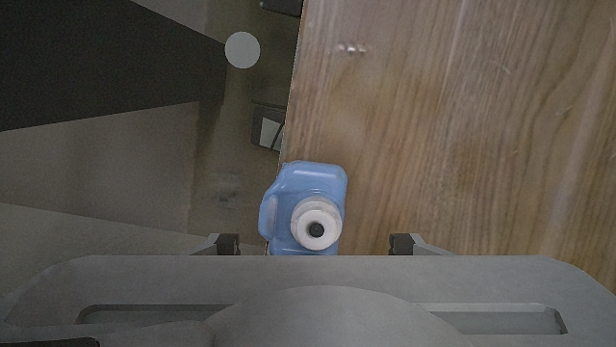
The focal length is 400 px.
**How far left/right must the TCP travel to sit in line with pixel (568, 124)? Give it in centimeters. Count left as positive.**
-18.8

**How far left/right must the TCP travel to sit in line with pixel (577, 13)? Give it in centimeters. Positive means left.**
-18.3

**How far left/right must the TCP travel to sit in line with pixel (7, 70)? Give it in centimeters. Use signs: + is left.**
24.0

**Forward distance along the gripper's axis, fingertips to pixel (577, 13)? Give it in centimeters.**
9.6

**What forward advance puts the fingertips level with pixel (568, 124)? Give it in centimeters.**
9.6

**how far do I still have to push forward to be even with pixel (7, 70)
Give it in centimeters.**
12.5

